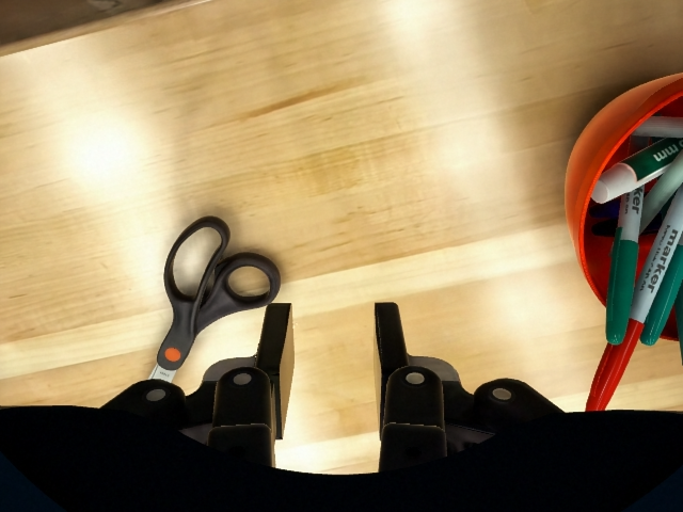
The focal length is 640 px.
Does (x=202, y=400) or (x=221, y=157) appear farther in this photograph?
(x=221, y=157)

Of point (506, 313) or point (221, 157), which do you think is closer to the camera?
point (221, 157)

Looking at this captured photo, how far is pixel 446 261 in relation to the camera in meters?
0.408

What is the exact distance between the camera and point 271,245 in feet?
1.329

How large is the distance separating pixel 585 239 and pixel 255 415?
30.1cm

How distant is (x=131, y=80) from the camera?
363 millimetres

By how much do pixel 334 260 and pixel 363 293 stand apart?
3.0 cm

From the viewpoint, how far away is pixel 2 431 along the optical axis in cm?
1.7

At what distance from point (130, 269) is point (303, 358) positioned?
12.9 cm

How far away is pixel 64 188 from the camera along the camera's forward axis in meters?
0.390

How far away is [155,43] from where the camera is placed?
355mm

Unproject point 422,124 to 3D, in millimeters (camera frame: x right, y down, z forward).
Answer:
(47, -76, 372)

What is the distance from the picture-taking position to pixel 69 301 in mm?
423

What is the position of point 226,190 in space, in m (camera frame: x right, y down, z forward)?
(-0.070, -0.040, 0.390)

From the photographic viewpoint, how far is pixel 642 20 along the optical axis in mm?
348

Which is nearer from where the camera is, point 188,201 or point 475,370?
point 188,201

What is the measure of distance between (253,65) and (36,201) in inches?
6.28

